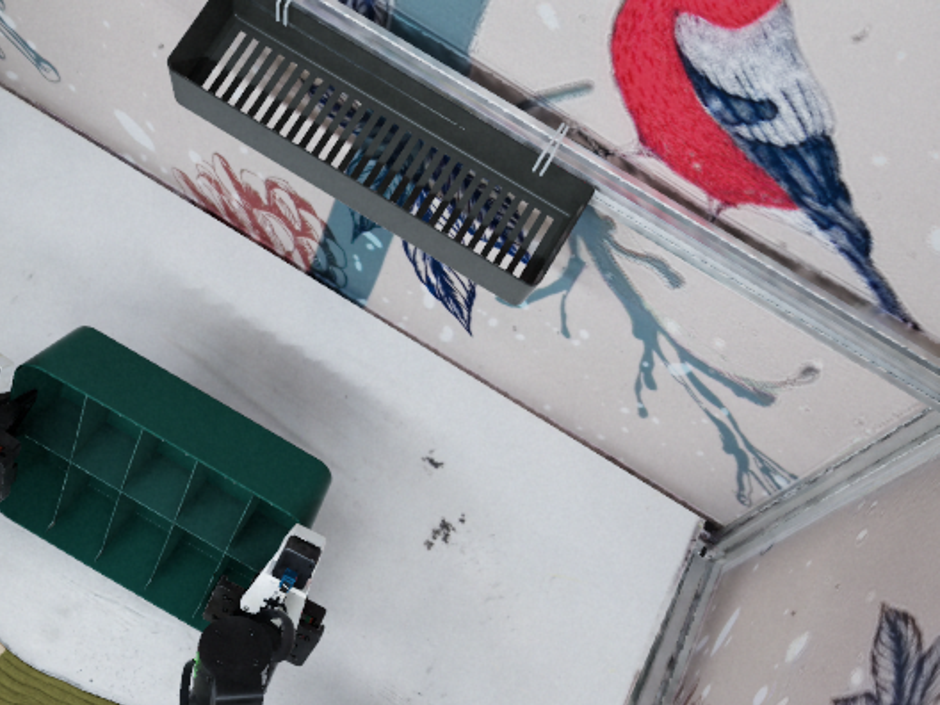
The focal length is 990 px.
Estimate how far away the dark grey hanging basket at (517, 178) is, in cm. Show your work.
Real size ≈ 41.1 cm
Edge pixels: (199, 11), (569, 233)
Apparent size = √((569 − 199)² + (233 − 11)²) = 431 px
Distance = focal length × real size / apparent size = 990 × 41.1 / 431 = 94.4 cm
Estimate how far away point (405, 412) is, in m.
1.251
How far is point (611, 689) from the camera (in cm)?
115.8
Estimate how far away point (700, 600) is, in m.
1.298
